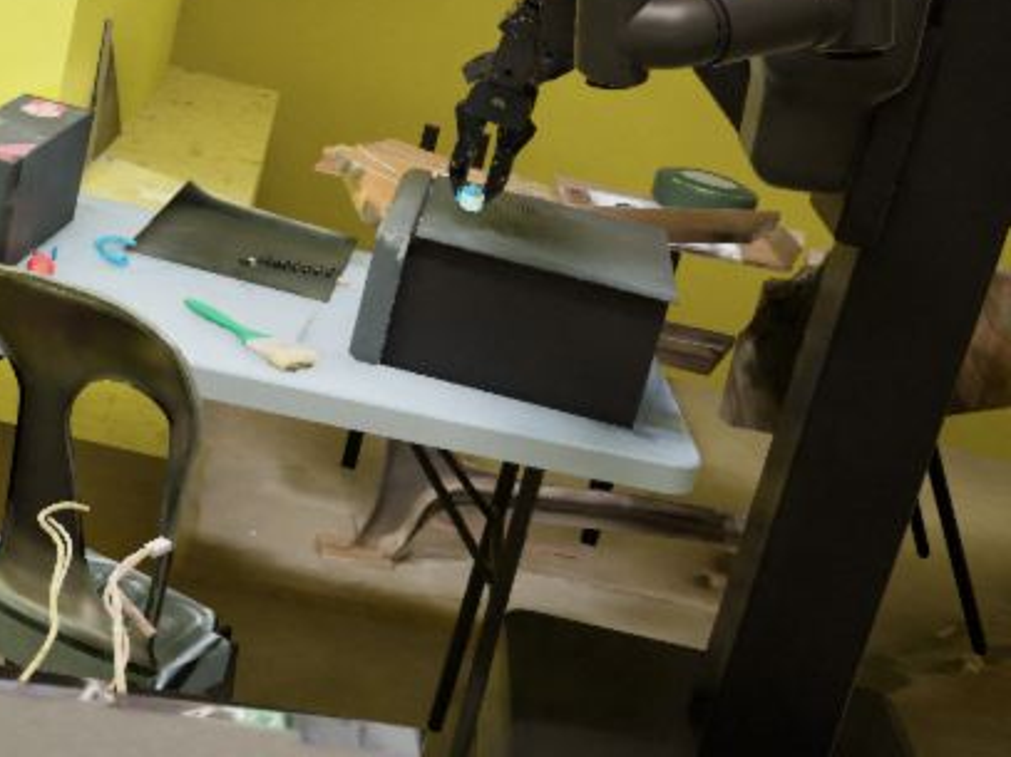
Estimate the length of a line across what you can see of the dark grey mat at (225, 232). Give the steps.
Actual span ~ 27.3 cm
Opposite edges: (156, 214), (347, 266)
Span in the image = sqrt((347 - 156)**2 + (266 - 214)**2) = 198 px
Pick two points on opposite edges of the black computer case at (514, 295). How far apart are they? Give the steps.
Actual span ~ 35.3 cm
Opposite edges: (370, 260), (660, 332)
Span in the image = sqrt((660 - 370)**2 + (332 - 260)**2) = 299 px
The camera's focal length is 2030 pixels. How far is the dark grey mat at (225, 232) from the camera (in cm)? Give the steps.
Depth = focal length * actual span / span in the image = 2030 * 27.3 / 198 = 279.9 cm
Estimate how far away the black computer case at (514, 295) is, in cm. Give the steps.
Depth = focal length * actual span / span in the image = 2030 * 35.3 / 299 = 239.7 cm
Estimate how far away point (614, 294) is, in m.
2.39
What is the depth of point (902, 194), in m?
2.39
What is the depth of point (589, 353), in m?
2.41
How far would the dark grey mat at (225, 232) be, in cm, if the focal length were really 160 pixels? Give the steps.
Depth = focal length * actual span / span in the image = 160 * 27.3 / 198 = 22.1 cm
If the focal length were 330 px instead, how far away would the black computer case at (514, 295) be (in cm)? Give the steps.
Depth = focal length * actual span / span in the image = 330 * 35.3 / 299 = 39.0 cm
